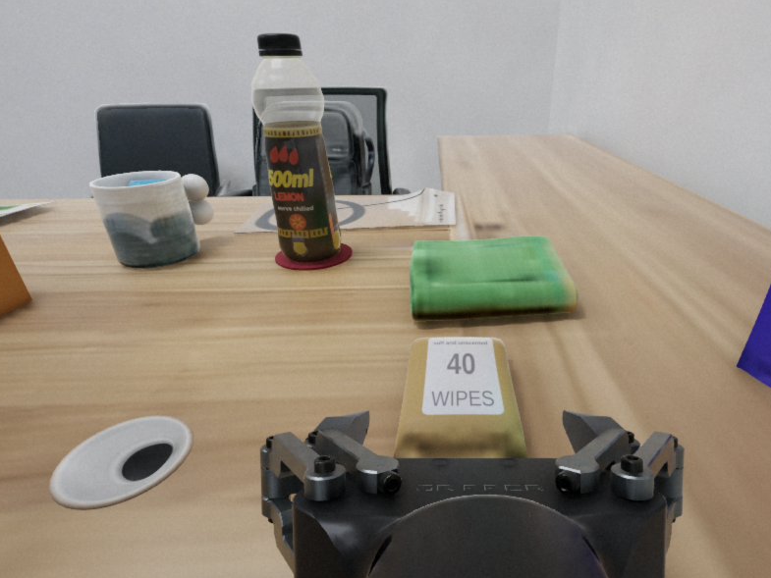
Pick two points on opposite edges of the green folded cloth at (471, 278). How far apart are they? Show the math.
Real size ~ 15.3 cm
Opposite edges: (409, 281), (568, 274)
Size in pixels = sqrt((568 - 409)**2 + (281 - 274)**2) = 159 px
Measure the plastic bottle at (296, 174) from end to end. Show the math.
Real size ~ 21.5 cm
Opposite edges: (281, 49), (308, 262)
Size in pixels = sqrt((308 - 281)**2 + (262 - 49)**2) = 215 px
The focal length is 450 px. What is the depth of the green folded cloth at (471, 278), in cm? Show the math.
Depth = focal length * real size / size in pixels = 450 * 15.3 / 159 = 43.3 cm
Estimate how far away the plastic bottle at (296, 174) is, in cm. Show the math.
Depth = focal length * real size / size in pixels = 450 * 21.5 / 215 = 45.0 cm
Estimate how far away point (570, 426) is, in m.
0.205
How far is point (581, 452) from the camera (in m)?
0.125
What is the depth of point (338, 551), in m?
0.099
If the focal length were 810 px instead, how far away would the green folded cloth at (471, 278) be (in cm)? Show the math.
Depth = focal length * real size / size in pixels = 810 * 15.3 / 159 = 77.9 cm
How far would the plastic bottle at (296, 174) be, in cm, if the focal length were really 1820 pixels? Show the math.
Depth = focal length * real size / size in pixels = 1820 * 21.5 / 215 = 182.0 cm
